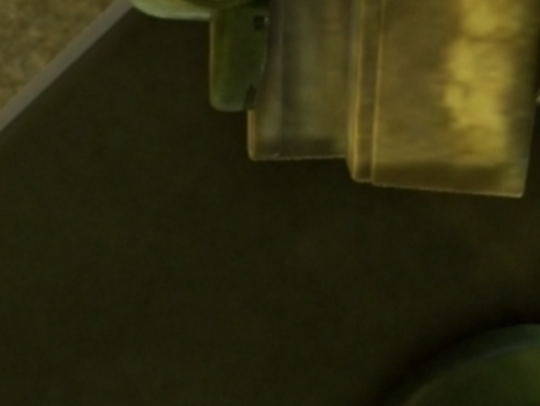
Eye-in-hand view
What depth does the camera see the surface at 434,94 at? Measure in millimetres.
Estimated at 160 millimetres.
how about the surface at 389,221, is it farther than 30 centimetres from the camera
no
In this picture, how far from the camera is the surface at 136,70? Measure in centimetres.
The surface at 136,70 sits about 19.7 centimetres away.
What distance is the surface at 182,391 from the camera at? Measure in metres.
It's roughly 0.236 metres from the lens.
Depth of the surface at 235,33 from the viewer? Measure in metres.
Depth: 0.132 metres.
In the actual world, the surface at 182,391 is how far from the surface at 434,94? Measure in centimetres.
I get 10.6 centimetres.
